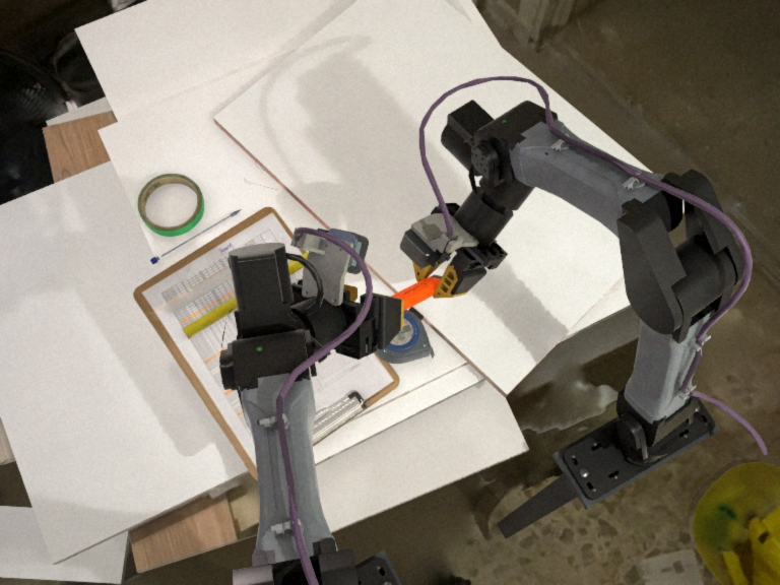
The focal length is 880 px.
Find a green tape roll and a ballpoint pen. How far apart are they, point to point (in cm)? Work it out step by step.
Green tape roll: at (200, 209), depth ≈ 123.5 cm
Ballpoint pen: at (167, 253), depth ≈ 122.3 cm
Gap in the image plane ≈ 7.6 cm
Depth gap = 123.5 - 122.3 = 1.2 cm
Distance = sqrt(gap in the image plane^2 + depth gap^2) = sqrt(7.6^2 + 1.2^2) = 7.7 cm
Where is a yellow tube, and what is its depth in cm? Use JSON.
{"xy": [229, 306], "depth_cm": 119.9}
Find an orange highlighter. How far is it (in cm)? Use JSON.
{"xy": [408, 293], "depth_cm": 107.7}
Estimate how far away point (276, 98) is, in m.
1.297
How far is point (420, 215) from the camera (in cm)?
124.0
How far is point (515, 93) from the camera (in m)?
1.309
